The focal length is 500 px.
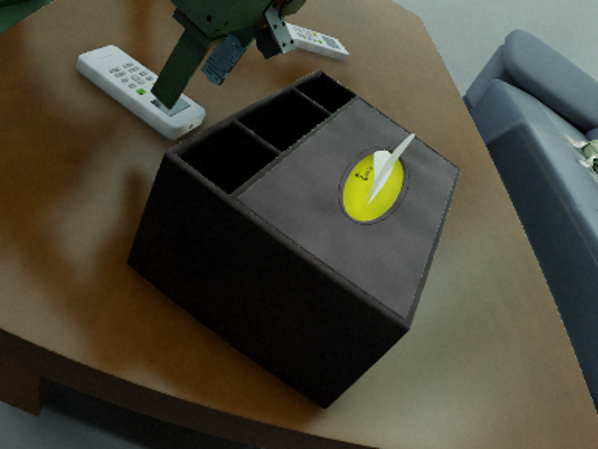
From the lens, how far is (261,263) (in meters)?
0.273

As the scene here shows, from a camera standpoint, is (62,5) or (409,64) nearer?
(62,5)

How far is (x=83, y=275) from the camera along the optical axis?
30.1cm

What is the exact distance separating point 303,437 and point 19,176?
10.39 inches

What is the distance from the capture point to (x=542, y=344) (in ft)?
1.569

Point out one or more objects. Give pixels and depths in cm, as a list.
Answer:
- white remote control (135,89): 43.9 cm
- dark tissue box organizer (281,232): 26.5 cm

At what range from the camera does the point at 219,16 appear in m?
0.308

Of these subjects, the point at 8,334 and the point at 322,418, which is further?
the point at 322,418

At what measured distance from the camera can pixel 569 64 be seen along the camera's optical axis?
186.2 cm

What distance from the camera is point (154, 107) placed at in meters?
0.433

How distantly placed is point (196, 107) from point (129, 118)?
0.219ft

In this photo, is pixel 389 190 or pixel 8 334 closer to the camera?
pixel 8 334

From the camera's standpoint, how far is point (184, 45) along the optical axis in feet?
1.191

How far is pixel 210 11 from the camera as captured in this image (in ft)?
1.012

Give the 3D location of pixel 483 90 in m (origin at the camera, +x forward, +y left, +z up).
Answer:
(1.901, -0.749, 0.544)

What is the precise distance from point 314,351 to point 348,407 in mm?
64

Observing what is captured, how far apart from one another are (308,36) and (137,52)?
0.326 m

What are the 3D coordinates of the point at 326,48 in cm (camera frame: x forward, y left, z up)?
(75.9, -4.1, 27.6)
